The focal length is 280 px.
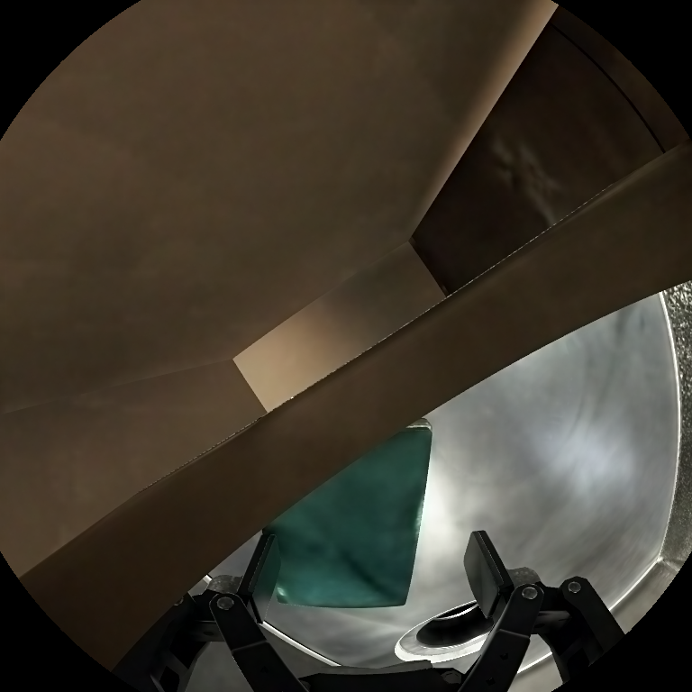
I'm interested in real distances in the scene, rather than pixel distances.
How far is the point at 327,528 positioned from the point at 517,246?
415 millimetres

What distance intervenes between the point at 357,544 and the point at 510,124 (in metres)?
0.393

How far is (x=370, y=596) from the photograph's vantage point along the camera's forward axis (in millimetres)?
107

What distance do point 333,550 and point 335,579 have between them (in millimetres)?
23

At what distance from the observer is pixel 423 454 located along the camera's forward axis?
10.3 cm

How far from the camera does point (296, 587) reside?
0.352 ft

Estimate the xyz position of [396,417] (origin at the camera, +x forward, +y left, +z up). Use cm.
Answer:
(2.0, -0.4, -0.5)

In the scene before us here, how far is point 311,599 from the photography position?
0.108 meters

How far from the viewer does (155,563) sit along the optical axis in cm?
1.4

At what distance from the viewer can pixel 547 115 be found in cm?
15.0

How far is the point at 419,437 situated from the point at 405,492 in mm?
26

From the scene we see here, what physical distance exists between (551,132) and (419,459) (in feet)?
1.034

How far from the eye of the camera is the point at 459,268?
55.4cm

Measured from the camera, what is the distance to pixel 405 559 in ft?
0.346

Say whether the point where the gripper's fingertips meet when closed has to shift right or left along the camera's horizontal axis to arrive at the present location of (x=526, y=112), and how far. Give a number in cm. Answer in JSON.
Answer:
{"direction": "right", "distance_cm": 17.5}

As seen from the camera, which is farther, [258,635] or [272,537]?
[272,537]

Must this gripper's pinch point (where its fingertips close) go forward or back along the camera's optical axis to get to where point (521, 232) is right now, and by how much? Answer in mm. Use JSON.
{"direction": "forward", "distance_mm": 199}

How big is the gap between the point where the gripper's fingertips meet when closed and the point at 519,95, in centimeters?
38.7

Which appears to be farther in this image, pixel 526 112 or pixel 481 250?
pixel 481 250

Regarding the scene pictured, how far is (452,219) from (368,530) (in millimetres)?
511

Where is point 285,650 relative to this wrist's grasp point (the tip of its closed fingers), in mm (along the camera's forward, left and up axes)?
(1, 55, -131)

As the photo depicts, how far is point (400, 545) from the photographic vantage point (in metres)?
0.105

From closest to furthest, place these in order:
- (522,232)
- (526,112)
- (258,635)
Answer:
1. (258,635)
2. (526,112)
3. (522,232)

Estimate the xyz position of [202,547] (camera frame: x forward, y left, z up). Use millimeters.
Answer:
(14, 10, -14)

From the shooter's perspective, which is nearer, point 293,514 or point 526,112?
point 293,514

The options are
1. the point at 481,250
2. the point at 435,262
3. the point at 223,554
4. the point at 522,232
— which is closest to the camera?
the point at 223,554

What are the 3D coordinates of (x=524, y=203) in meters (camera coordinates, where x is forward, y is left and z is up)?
(0.268, -0.227, 0.181)
